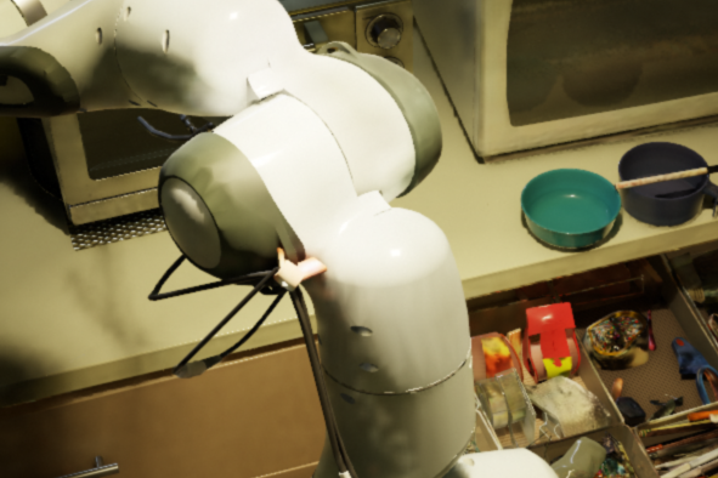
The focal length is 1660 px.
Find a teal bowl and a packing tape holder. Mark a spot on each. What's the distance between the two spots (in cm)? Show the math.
Teal bowl: pixel (583, 211), depth ≈ 196.8 cm
Packing tape holder: pixel (560, 326), depth ≈ 199.4 cm
Offset in the image plane ≈ 14.1 cm
Depth offset = 199.4 - 196.8 = 2.6 cm
Total distance = √(offset in the image plane² + depth offset²) = √(14.1² + 2.6²) = 14.3 cm
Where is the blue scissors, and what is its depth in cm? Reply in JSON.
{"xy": [690, 358], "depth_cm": 203.8}
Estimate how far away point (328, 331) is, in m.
1.16
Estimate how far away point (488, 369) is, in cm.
198.5
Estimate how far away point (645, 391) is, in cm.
203.1
